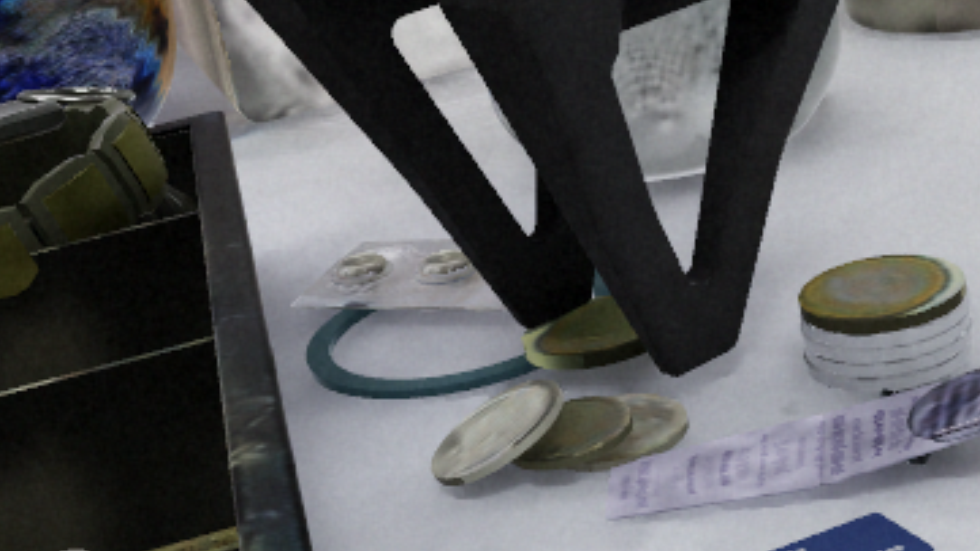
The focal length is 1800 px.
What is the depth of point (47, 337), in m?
0.327
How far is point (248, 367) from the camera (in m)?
0.248
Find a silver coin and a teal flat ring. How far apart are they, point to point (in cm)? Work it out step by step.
Silver coin: at (487, 424), depth ≈ 28.4 cm
Teal flat ring: at (335, 373), depth ≈ 32.4 cm
Offset across the image ≈ 3.2 cm
Depth offset = 32.4 - 28.4 = 4.0 cm
Total distance = sqrt(offset across the image^2 + depth offset^2) = sqrt(3.2^2 + 4.0^2) = 5.1 cm
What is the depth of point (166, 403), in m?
0.266
